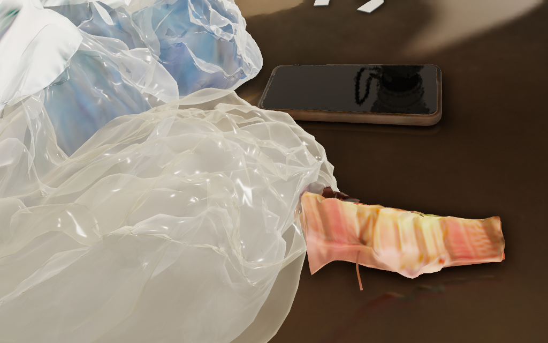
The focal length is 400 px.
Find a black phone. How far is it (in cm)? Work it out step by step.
Position in the image: (418, 97)
Opposite edges: (262, 95), (441, 95)
Span in pixels = 441 − 262 = 179 px
Real span ≈ 16.4 cm
Depth = focal length × real span / span in pixels = 400 × 16.4 / 179 = 36.6 cm
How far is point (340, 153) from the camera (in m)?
0.33
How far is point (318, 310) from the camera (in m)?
0.24
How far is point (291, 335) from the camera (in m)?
0.23
